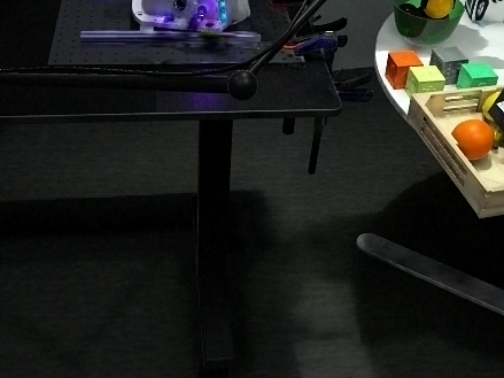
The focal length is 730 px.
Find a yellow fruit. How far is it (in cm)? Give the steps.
Position in the image: (440, 5)
Opposite edges: (428, 0), (452, 7)
Size in pixels = √((452 - 428)² + (7 - 0)²) = 25 px
Physical size ≈ 5.1 cm
Distance = focal length × physical size / size in pixels = 730 × 5.1 / 25 = 148.9 cm
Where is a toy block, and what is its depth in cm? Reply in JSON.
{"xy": [487, 6], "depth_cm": 166.0}
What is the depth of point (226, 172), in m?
1.650
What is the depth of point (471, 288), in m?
2.000
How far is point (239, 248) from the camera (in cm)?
208.6
